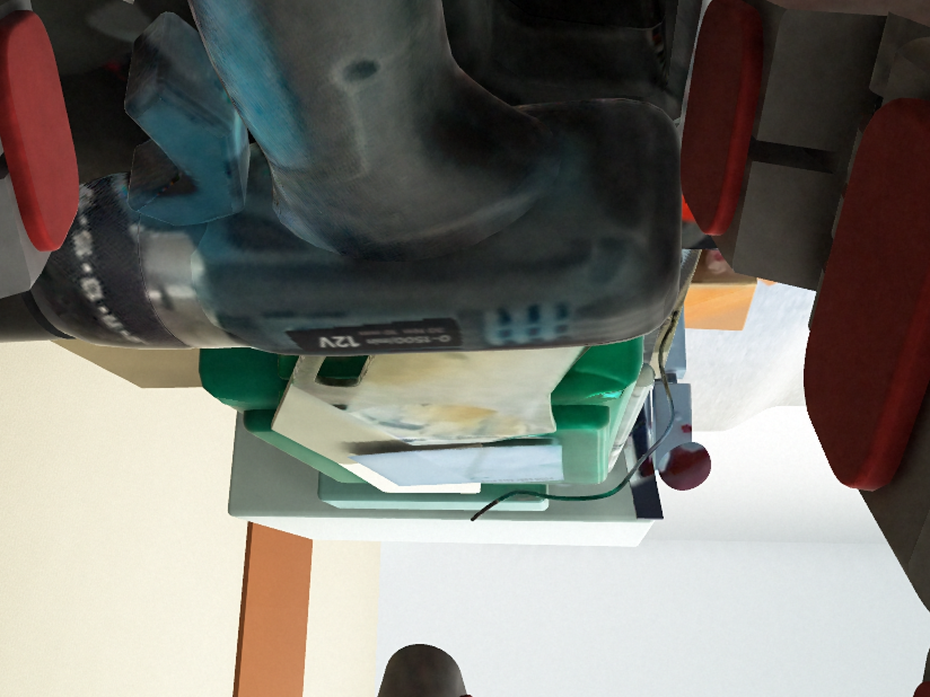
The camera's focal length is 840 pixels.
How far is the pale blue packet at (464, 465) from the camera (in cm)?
67.8
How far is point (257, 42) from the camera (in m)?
0.123
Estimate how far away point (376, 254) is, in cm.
18.3
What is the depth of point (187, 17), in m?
0.183
